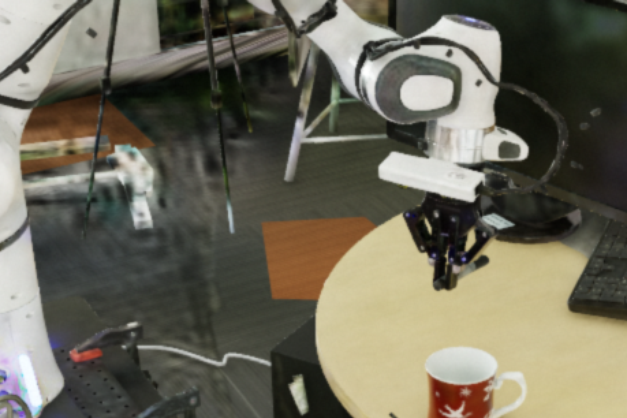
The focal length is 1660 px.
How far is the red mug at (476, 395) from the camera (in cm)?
211.7
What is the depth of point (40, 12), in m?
1.86
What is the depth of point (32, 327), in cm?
206.5
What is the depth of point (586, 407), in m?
2.20
